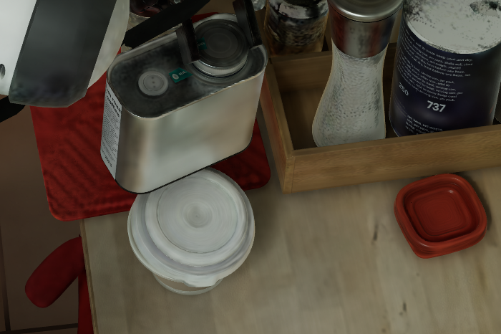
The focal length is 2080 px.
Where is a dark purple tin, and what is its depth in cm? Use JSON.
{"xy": [470, 89], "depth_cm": 162.0}
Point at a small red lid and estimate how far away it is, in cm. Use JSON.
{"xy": [454, 208], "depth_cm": 166.6}
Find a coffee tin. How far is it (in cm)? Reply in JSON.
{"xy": [173, 134], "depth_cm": 150.3}
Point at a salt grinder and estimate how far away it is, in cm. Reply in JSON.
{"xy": [347, 116], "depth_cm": 164.9}
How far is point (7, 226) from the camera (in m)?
2.73
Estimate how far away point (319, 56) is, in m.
1.70
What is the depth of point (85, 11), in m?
1.07
